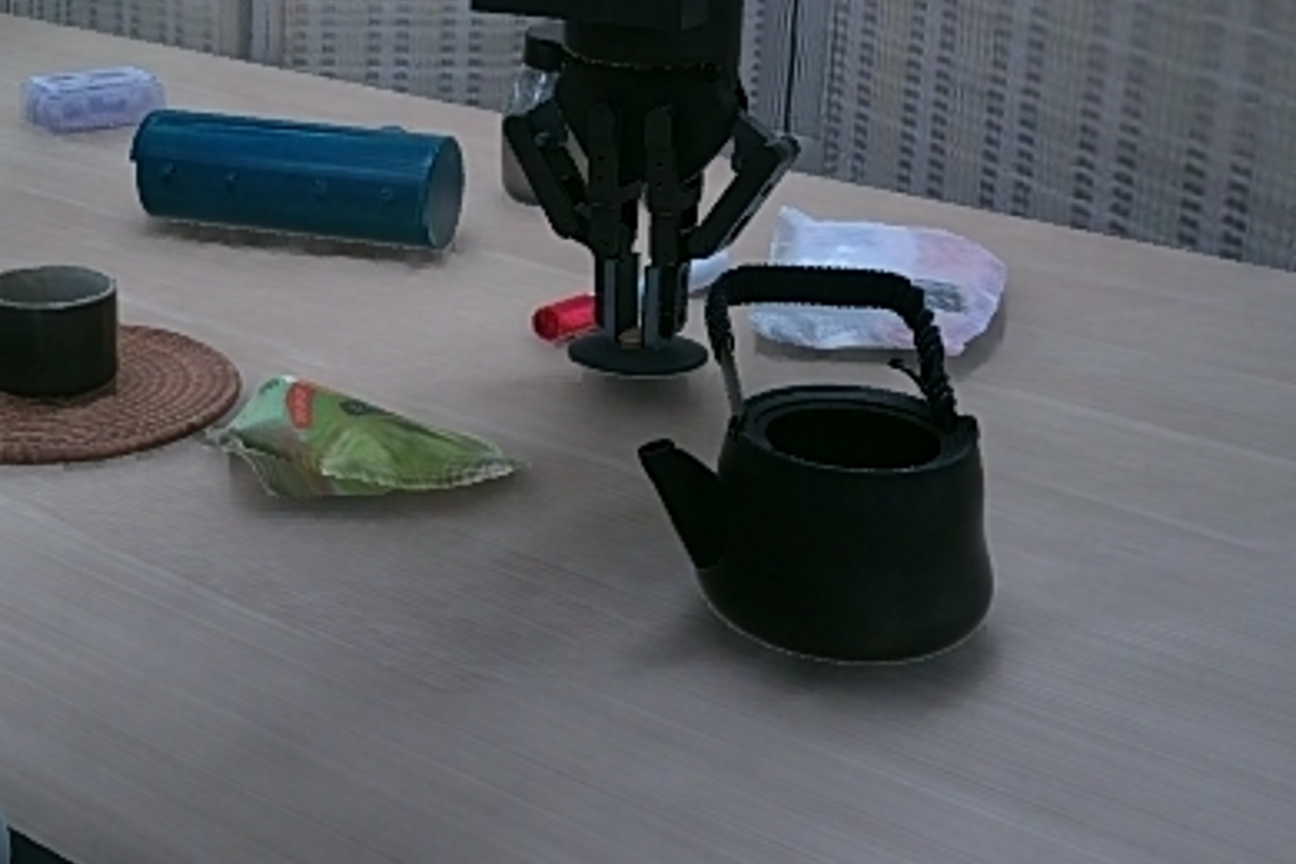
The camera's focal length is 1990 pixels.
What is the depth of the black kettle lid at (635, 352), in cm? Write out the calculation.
Actual span: about 6.0 cm
Endpoints: (569, 352), (707, 352)
Apparent span = 707 - 569 = 138 px
Distance = focal length * actual span / apparent span = 1990 * 6.0 / 138 = 86.5 cm
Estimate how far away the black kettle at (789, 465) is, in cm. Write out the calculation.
Actual span: about 10.3 cm
Endpoints: (651, 479), (980, 448)
Apparent span = sqrt((980 - 651)^2 + (479 - 448)^2) = 330 px
Distance = focal length * actual span / apparent span = 1990 * 10.3 / 330 = 62.1 cm
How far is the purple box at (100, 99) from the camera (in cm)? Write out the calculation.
Actual span: about 9.6 cm
Endpoints: (20, 109), (162, 92)
Apparent span = sqrt((162 - 20)^2 + (109 - 92)^2) = 143 px
Distance = focal length * actual span / apparent span = 1990 * 9.6 / 143 = 133.6 cm
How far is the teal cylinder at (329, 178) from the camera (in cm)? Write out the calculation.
Actual span: about 18.3 cm
Endpoints: (129, 156), (461, 193)
Apparent span = sqrt((461 - 129)^2 + (193 - 156)^2) = 334 px
Distance = focal length * actual span / apparent span = 1990 * 18.3 / 334 = 109.0 cm
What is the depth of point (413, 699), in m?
0.610
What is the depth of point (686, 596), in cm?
67.9
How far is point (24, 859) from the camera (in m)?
0.488
